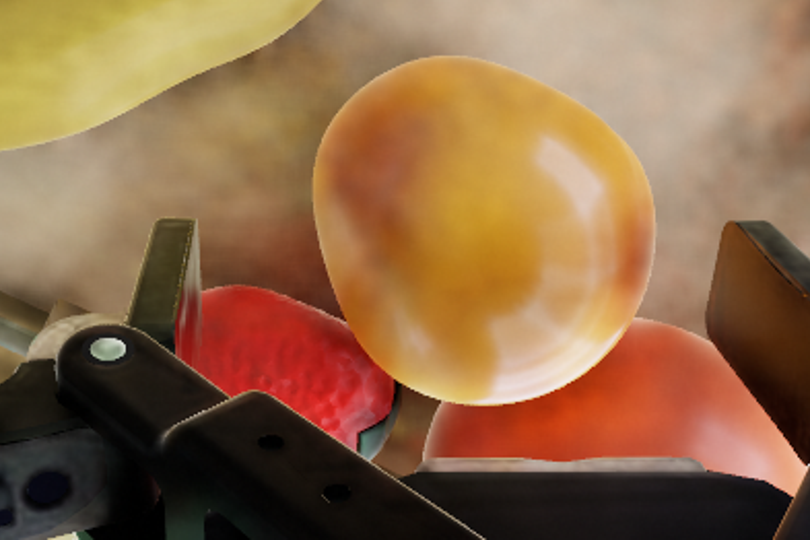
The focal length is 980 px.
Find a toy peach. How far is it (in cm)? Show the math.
Position in the image: (541, 250)
Edge pixels: (484, 60), (484, 406)
Apparent size = 406 - 60 = 346 px
Actual size ≈ 5.6 cm
Depth = focal length × actual size / apparent size = 980 × 5.6 / 346 = 15.9 cm
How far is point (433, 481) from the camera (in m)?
0.098
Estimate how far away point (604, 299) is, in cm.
15.2
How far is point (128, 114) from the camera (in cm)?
19.9
